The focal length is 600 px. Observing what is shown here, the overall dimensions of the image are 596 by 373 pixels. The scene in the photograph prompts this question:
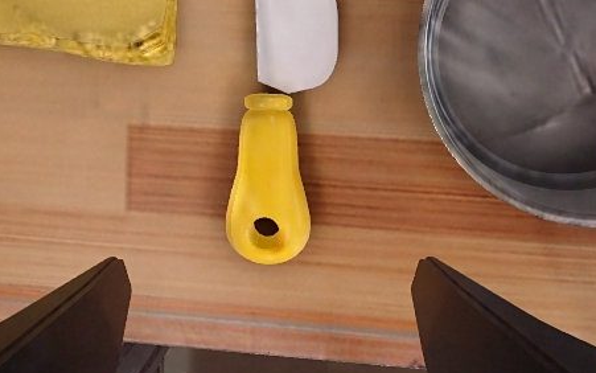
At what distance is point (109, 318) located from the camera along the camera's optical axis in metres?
0.106

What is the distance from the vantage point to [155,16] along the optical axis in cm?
19.2

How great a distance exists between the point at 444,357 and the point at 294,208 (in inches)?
3.62

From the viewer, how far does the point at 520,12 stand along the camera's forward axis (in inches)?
7.37

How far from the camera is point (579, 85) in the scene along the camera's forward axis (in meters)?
0.191

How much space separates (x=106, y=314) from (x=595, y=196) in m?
0.149

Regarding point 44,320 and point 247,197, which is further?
point 247,197

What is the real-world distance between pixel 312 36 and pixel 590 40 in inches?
3.39

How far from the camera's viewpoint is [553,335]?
0.077 metres

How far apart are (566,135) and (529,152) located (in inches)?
0.49

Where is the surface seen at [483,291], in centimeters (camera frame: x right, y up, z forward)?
(2.8, -1.6, 9.4)

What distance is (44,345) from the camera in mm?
78

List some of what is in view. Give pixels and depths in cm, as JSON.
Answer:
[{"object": "knife", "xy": [301, 35], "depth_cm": 18.7}]

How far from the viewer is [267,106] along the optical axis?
185mm

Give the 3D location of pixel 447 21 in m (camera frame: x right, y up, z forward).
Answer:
(0.047, 0.053, 0.189)

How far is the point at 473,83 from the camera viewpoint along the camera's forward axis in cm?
19.3
